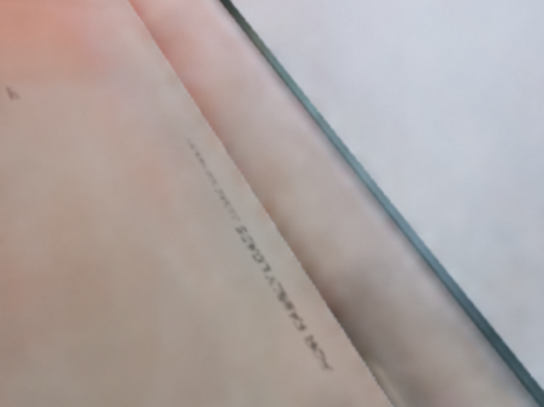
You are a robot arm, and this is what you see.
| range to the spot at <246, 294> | 15.8 centimetres |
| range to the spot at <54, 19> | 19.6 centimetres |
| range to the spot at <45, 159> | 15.4 centimetres |
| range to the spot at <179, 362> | 13.4 centimetres |
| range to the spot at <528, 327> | 15.3 centimetres |
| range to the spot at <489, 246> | 15.8 centimetres |
